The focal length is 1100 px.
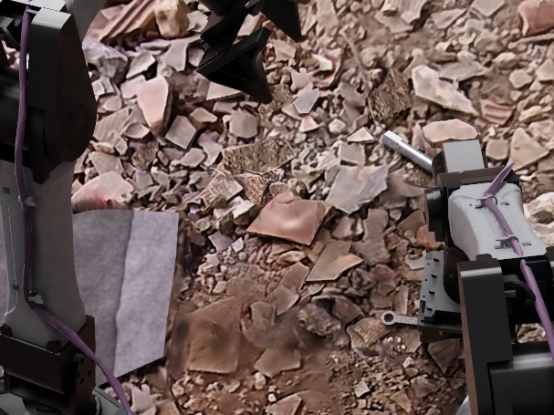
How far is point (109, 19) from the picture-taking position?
5.008ft

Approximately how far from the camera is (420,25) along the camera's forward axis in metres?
1.493

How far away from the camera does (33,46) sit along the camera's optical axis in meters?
0.832

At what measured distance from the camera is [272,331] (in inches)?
49.60

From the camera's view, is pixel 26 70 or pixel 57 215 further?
pixel 57 215

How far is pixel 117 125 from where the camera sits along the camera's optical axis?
1.431 metres

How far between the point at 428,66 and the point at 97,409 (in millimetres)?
648

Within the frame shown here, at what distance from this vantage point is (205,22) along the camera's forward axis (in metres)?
1.512

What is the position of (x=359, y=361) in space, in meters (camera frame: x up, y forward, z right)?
(-0.174, 1.236, 0.093)

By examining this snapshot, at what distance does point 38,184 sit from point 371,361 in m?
0.492

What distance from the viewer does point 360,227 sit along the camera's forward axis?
1313mm

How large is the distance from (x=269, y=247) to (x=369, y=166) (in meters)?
0.166

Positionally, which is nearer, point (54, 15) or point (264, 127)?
point (54, 15)

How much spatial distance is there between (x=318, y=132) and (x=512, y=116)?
0.246 m

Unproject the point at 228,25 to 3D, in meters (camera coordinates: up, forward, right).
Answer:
(0.176, 1.070, -0.047)

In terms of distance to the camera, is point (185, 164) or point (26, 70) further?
point (185, 164)

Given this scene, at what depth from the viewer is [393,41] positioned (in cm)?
147.5

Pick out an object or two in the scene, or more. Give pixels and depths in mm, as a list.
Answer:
- short grey metal pipe (412, 150): 1364 mm
- large reddish slab (297, 227): 1317 mm
